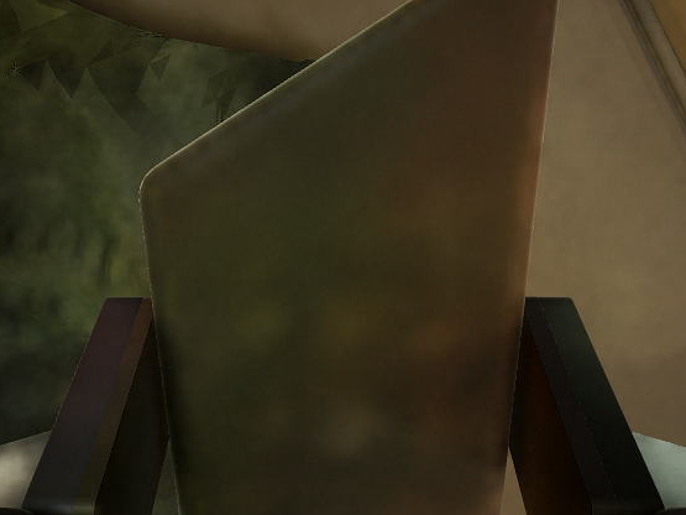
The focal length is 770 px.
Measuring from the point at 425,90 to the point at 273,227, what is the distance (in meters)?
0.03

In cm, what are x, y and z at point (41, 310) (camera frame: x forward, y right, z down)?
(26.1, -10.3, 1.8)

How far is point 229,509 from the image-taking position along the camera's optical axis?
10.8cm

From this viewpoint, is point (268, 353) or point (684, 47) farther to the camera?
point (684, 47)

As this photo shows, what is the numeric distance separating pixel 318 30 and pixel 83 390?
20.4cm

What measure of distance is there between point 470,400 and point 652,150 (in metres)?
0.21

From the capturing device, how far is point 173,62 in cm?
25.5

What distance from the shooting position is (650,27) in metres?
0.28

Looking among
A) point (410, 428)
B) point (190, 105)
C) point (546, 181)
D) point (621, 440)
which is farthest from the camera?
point (546, 181)

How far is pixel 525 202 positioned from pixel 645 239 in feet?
0.70

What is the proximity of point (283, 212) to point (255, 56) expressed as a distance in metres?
0.18

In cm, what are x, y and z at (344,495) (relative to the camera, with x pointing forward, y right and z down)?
(10.8, 0.0, 3.4)

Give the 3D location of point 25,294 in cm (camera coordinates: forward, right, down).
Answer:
(26.1, -10.9, 1.3)

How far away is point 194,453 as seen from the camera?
0.11m

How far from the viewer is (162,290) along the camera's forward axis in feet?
0.33

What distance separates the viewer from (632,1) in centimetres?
28.0

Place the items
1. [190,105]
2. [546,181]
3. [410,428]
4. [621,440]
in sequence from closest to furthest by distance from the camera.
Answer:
1. [621,440]
2. [410,428]
3. [190,105]
4. [546,181]

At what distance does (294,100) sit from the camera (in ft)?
0.31

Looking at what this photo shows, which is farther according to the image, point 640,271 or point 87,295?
point 640,271

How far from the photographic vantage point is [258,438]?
0.11 m

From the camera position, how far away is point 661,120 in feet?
0.94

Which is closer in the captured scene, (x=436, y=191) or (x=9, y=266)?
(x=436, y=191)

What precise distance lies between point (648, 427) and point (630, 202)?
8.9 centimetres
